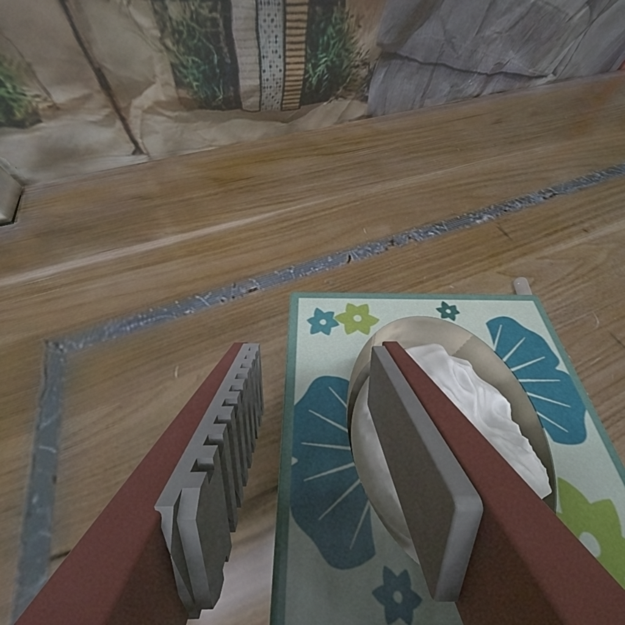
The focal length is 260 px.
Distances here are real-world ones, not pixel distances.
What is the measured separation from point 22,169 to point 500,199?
2.076 feet

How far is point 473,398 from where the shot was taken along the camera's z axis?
0.090m

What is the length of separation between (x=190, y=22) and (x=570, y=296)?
1.638 feet

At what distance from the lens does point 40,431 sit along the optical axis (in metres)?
0.208

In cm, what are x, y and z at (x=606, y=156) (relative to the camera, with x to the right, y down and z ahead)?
(45.3, -24.0, 40.7)

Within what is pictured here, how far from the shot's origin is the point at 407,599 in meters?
0.068

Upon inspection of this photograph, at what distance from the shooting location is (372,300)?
0.380 feet

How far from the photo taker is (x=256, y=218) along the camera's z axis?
0.330 meters

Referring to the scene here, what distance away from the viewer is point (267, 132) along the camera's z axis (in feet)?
1.413

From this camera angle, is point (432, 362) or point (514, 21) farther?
point (514, 21)

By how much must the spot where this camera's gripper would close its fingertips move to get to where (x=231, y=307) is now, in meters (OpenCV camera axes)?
(-0.083, -0.022, 0.196)

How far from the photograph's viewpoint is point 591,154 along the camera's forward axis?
40.9cm

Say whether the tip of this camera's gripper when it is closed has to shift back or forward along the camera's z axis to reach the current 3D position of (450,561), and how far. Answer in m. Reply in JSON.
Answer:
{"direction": "back", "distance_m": 0.038}

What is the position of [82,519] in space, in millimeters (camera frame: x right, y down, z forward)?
(-158, 142, 181)

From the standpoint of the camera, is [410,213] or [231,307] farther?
[410,213]

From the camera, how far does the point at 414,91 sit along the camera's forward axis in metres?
0.455

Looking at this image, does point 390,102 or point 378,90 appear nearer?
point 378,90

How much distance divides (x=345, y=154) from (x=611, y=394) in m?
0.413

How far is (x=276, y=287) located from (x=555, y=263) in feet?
1.032

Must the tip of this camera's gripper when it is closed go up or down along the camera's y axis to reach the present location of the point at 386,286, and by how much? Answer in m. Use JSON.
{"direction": "up", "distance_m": 0.044}

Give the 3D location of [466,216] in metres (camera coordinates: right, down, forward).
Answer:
(0.196, -0.122, 0.336)

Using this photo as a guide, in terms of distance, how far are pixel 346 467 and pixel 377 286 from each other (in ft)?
0.721

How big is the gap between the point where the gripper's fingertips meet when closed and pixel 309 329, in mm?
40

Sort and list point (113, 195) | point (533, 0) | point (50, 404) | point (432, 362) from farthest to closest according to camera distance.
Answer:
point (533, 0) > point (113, 195) > point (50, 404) > point (432, 362)

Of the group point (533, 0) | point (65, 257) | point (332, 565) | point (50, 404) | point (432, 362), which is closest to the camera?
point (332, 565)

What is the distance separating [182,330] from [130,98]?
0.300 m

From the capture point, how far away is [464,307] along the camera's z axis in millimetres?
115
